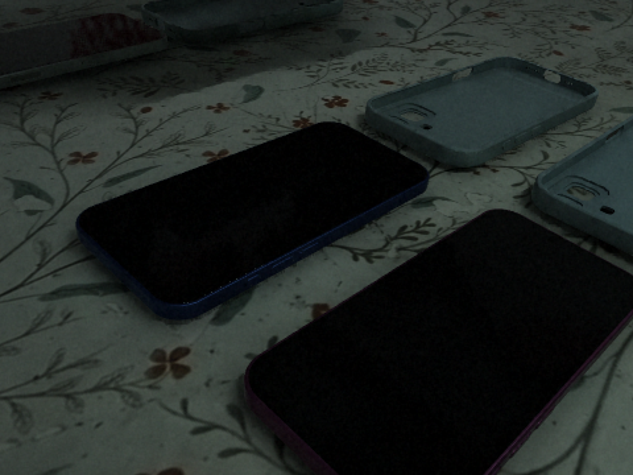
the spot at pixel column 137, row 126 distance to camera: 32.3 cm
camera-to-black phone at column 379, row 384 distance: 18.0 cm
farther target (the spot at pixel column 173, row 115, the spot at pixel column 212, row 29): The spot at pixel column 212, row 29
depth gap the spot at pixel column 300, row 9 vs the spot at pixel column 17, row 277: 24.0 cm
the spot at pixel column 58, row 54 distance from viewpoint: 37.0 cm
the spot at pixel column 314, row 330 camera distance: 19.5 cm
